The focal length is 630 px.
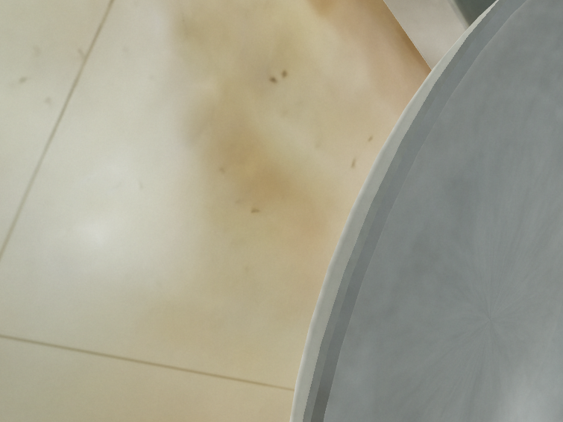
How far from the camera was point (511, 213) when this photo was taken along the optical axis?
0.16 metres

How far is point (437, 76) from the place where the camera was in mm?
93

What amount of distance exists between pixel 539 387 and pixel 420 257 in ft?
0.31

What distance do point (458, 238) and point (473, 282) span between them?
0.053 feet

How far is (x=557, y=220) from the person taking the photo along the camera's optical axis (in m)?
0.18

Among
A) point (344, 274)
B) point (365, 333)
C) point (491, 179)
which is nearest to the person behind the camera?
point (344, 274)

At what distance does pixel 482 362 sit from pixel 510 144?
5.8 cm

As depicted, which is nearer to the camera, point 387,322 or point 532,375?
point 387,322

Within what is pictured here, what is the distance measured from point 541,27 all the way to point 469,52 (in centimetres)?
5.3

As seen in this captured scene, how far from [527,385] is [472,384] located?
3.8 centimetres

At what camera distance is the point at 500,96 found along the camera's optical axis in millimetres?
136

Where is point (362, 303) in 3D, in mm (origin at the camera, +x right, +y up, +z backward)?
(15, -17, -117)

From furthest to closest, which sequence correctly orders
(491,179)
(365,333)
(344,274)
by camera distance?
1. (491,179)
2. (365,333)
3. (344,274)

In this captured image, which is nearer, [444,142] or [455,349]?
[444,142]

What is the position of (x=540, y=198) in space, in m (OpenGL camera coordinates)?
(0.068, 0.003, -0.165)

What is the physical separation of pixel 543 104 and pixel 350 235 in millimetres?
88

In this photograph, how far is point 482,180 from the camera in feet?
0.47

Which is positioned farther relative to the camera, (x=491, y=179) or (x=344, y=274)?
(x=491, y=179)

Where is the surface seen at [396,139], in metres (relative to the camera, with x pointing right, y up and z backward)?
(0.016, 0.010, -0.091)

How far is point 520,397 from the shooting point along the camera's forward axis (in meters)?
0.19

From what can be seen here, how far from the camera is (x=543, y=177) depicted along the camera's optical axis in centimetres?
16.4

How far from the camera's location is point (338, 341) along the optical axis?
0.08 meters

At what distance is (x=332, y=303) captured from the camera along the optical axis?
8.6cm
